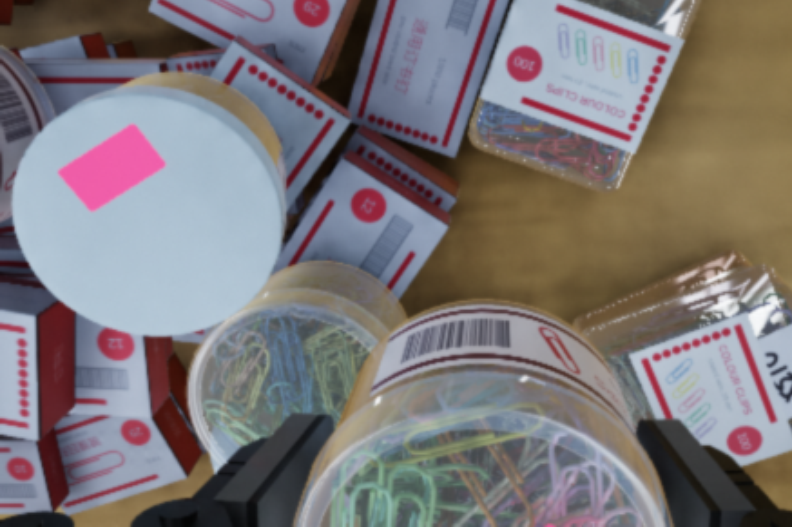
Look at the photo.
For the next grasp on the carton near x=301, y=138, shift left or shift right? Left.
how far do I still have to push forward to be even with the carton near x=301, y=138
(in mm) ~87 millimetres.
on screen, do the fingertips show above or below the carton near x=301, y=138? Below.
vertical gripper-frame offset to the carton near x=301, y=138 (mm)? Up 58 millimetres.
